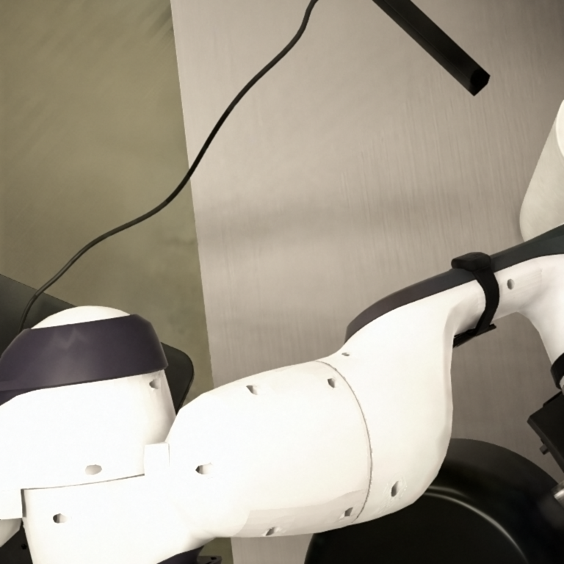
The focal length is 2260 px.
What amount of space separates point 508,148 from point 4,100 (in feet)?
3.76

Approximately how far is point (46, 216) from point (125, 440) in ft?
5.47

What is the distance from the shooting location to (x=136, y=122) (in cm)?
311.2

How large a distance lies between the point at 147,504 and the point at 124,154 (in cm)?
169.8

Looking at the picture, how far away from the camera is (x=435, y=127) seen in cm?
215.3

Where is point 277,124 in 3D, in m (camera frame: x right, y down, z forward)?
(-0.005, -0.150, 2.152)

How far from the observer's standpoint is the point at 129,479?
1436mm

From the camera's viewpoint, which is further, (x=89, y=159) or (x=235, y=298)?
(x=89, y=159)

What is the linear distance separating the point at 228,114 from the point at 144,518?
0.54m

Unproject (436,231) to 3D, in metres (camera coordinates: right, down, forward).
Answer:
(0.145, -0.047, 2.127)

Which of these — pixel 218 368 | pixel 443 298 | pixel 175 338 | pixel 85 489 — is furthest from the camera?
pixel 175 338

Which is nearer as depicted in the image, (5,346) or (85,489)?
(85,489)

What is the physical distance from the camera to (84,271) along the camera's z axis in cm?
305.9

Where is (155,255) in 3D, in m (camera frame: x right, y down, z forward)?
(-0.171, -0.035, 3.065)

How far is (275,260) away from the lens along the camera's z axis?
2118 millimetres

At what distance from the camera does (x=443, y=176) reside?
2.14m

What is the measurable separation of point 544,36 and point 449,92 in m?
0.11

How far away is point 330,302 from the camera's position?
2109mm

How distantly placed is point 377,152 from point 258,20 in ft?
0.57

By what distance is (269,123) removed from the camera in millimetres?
2152

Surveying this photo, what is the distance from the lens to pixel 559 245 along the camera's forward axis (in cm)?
159.6

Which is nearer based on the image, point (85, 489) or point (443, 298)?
point (85, 489)

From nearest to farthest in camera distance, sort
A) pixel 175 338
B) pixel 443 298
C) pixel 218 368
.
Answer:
1. pixel 443 298
2. pixel 218 368
3. pixel 175 338
